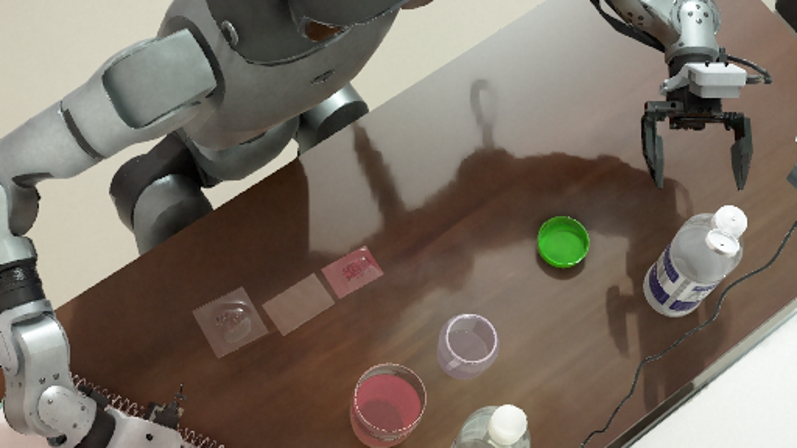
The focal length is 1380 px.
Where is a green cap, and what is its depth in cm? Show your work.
Position in the image: (562, 249)
Opposite edges: (537, 241), (588, 241)
Apparent size = 588 − 537 = 51 px
Real size ≈ 5.7 cm
Distance from the camera = focal length × real size ÷ apparent size = 1380 × 5.7 ÷ 51 = 154.2 cm
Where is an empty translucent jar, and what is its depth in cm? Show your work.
Position in the image: (466, 349)
Opposite edges: (468, 314), (468, 379)
Apparent size = 379 − 314 = 65 px
Real size ≈ 6.8 cm
Distance from the camera = focal length × real size ÷ apparent size = 1380 × 6.8 ÷ 65 = 144.4 cm
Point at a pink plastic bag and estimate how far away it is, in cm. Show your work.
Position in the image: (358, 266)
Opposite edges: (330, 284), (374, 259)
Apparent size = √((374 − 330)² + (284 − 259)²) = 51 px
Real size ≈ 5.5 cm
Distance from the camera = focal length × real size ÷ apparent size = 1380 × 5.5 ÷ 51 = 148.8 cm
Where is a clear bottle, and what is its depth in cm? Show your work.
Position in the image: (687, 273)
Opposite edges: (666, 247), (717, 286)
Apparent size = √((717 − 666)² + (286 − 247)²) = 64 px
Real size ≈ 6.5 cm
Distance from the camera = focal length × real size ÷ apparent size = 1380 × 6.5 ÷ 64 = 140.2 cm
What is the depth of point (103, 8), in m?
2.433
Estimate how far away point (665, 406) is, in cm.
226.7
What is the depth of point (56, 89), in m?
2.364
